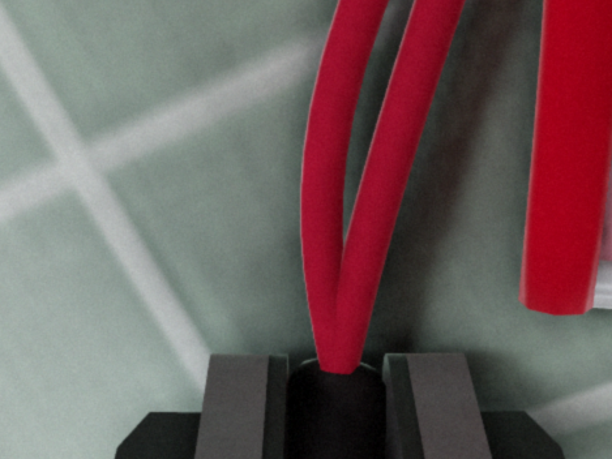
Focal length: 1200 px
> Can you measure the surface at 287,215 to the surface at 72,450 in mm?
37
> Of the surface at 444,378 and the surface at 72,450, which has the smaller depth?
surface at 444,378
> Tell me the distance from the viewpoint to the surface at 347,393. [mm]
103
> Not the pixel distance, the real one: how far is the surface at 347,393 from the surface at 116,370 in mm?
27
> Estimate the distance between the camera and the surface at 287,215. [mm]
107
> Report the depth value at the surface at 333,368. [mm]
102
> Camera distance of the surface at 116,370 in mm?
118
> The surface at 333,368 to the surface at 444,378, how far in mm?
10
